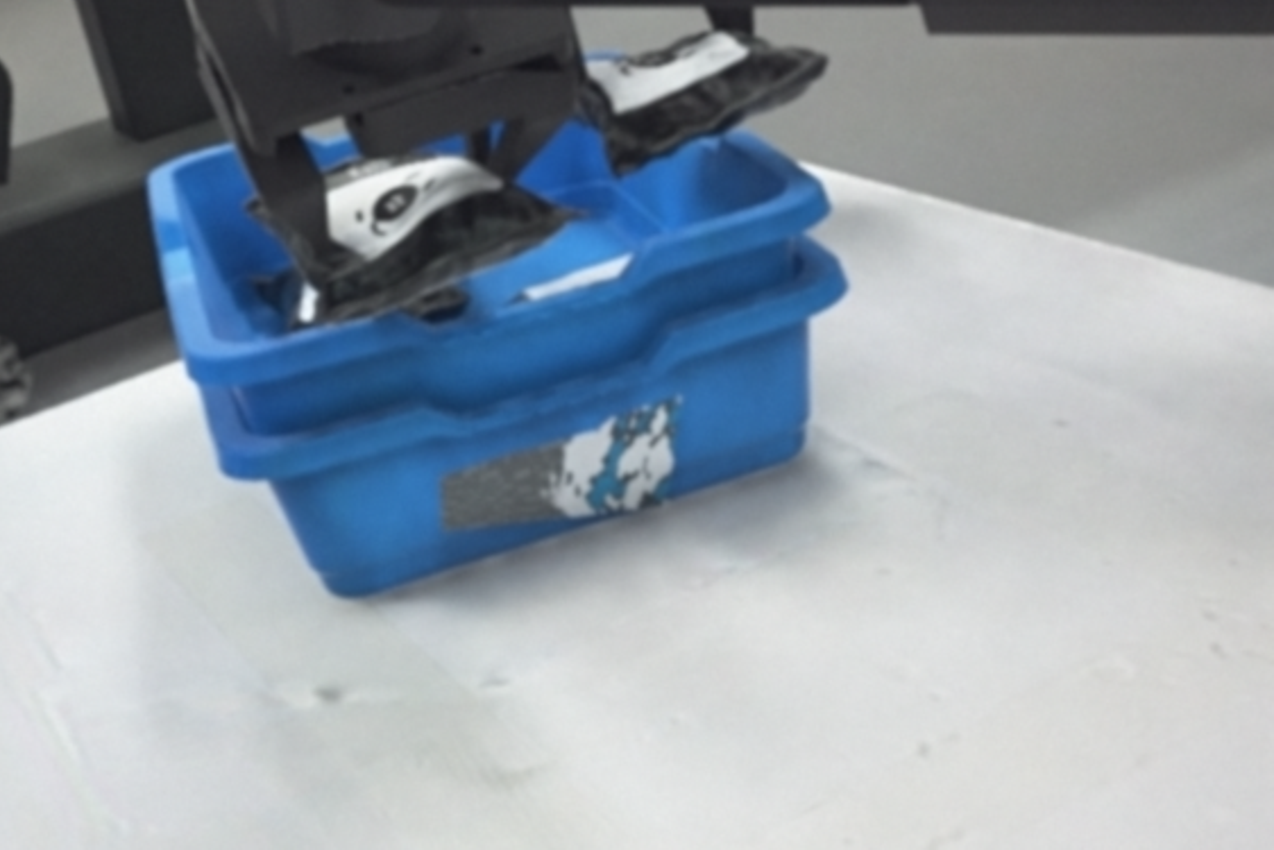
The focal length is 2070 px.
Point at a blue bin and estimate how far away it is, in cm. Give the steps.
Pixel: (520, 465)
Opposite edges: (272, 493), (811, 358)
Span in pixels = √((811 - 272)² + (493 - 358)²) = 556 px
Physical span ≈ 20.1 cm
Depth = focal length · physical span / span in pixels = 2070 · 20.1 / 556 = 74.8 cm
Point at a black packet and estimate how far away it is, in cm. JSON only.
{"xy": [622, 100], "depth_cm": 75.6}
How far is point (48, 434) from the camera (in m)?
1.003
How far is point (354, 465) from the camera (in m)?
0.724
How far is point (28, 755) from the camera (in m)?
0.705
